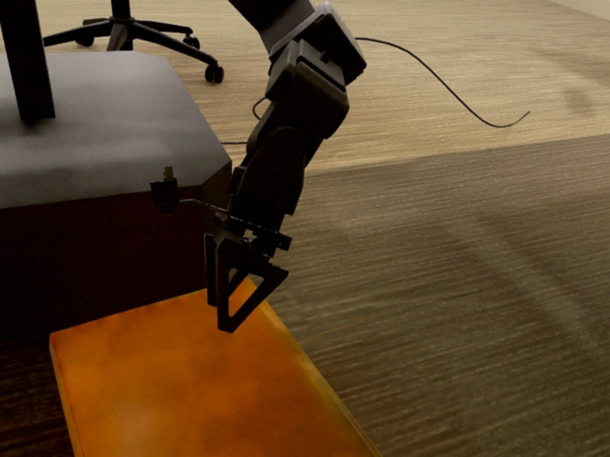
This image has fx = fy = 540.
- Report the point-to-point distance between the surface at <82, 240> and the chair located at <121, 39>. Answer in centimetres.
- 116 cm
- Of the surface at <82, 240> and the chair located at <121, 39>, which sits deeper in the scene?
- the chair located at <121, 39>
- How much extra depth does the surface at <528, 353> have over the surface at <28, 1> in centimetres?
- 12 cm
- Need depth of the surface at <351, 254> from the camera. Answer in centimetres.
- 107 cm
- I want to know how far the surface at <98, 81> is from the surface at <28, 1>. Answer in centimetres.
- 25 cm
